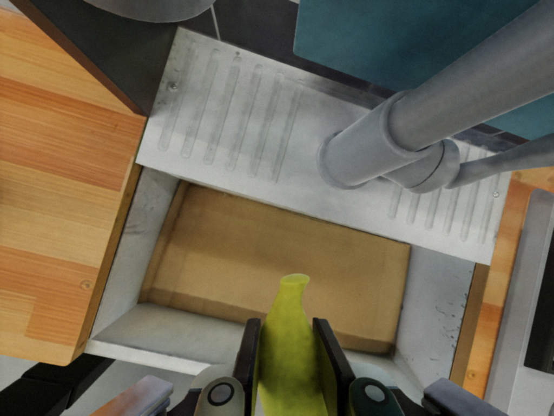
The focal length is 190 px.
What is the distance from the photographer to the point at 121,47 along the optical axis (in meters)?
0.11

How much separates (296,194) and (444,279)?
0.655 feet

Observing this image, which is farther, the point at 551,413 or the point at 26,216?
the point at 551,413

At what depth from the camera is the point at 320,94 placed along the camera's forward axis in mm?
168

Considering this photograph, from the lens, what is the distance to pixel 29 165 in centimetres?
14.5

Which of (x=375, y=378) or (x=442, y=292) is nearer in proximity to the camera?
(x=375, y=378)

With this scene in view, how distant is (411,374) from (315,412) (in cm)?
23.0

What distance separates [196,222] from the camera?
245 millimetres

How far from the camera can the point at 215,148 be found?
160mm

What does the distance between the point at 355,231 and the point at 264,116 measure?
0.20 meters

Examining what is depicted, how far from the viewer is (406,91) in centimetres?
9.4

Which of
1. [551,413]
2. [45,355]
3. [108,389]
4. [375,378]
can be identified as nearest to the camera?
[375,378]

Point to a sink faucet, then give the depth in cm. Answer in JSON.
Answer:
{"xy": [471, 82], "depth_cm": 5.8}

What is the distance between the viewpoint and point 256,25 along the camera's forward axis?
0.452 ft

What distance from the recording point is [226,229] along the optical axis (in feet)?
0.82

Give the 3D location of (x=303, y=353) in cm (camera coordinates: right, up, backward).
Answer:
(1.1, -5.9, -7.9)

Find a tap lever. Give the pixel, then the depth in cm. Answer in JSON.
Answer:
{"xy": [528, 154], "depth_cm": 8.6}

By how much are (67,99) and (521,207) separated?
1.317 feet

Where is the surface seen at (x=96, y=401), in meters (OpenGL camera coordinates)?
(-0.617, -0.660, -0.665)
